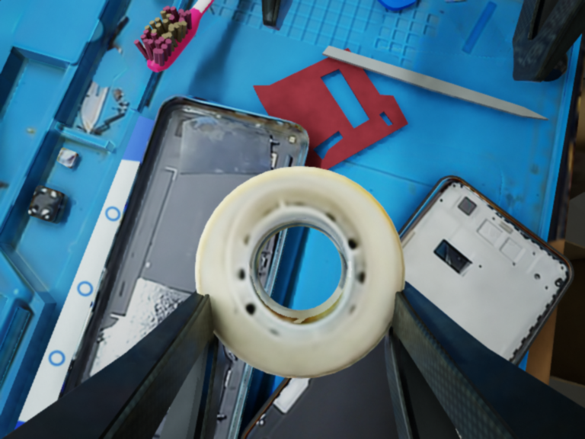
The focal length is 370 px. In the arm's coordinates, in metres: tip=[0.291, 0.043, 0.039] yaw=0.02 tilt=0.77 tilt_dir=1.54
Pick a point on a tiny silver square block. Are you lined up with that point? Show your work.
Tiny silver square block: pixel (69, 161)
Where the gripper would land if it went straight down: (292, 298)
Error right in the picture ≈ -0.111 m
Error up in the picture ≈ 0.070 m
Picture right, in the arm's axes = (cos(yaw), sin(yaw)) = (cos(0.02), sin(0.02)) = (1.000, 0.020)
Picture up, in the arm's axes = (-sin(yaw), cos(yaw)) = (-0.020, 1.000)
Move = error right × picture right + error up × picture up = -0.111 × (1.000, 0.020) + 0.070 × (-0.020, 1.000) = (-0.112, 0.068) m
New position = tip + move = (0.291, 0.043) + (-0.112, 0.068) = (0.179, 0.111) m
Length of the move = √((-0.112)² + 0.068²) = 0.131 m
Lined up (within 0.02 m)? 0.131 ≥ 0.02, so no
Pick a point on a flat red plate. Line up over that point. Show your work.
Flat red plate: pixel (302, 107)
Where the gripper would land if it went straight down: (292, 298)
Error right in the picture ≈ 0.008 m
Error up in the picture ≈ 0.099 m
Picture right, in the arm's axes = (cos(yaw), sin(yaw)) = (cos(0.02), sin(0.02)) = (1.000, 0.020)
Picture up, in the arm's axes = (-sin(yaw), cos(yaw)) = (-0.020, 1.000)
Move = error right × picture right + error up × picture up = 0.008 × (1.000, 0.020) + 0.099 × (-0.020, 1.000) = (0.006, 0.099) m
New position = tip + move = (0.291, 0.043) + (0.006, 0.099) = (0.297, 0.142) m
Length of the move = √(0.006² + 0.099²) = 0.099 m
Lined up before the move (within 0.02 m)? 0.099 ≥ 0.02, so no
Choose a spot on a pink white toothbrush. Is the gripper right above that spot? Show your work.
Pink white toothbrush: pixel (178, 37)
Where the gripper would land if it went straight down: (292, 298)
Error right in the picture ≈ -0.052 m
Error up in the picture ≈ 0.122 m
Picture right, in the arm's axes = (cos(yaw), sin(yaw)) = (cos(0.02), sin(0.02)) = (1.000, 0.020)
Picture up, in the arm's axes = (-sin(yaw), cos(yaw)) = (-0.020, 1.000)
Move = error right × picture right + error up × picture up = -0.052 × (1.000, 0.020) + 0.122 × (-0.020, 1.000) = (-0.054, 0.121) m
New position = tip + move = (0.291, 0.043) + (-0.054, 0.121) = (0.237, 0.164) m
Length of the move = √((-0.054)² + 0.121²) = 0.133 m
Lined up (within 0.02 m)? 0.133 ≥ 0.02, so no
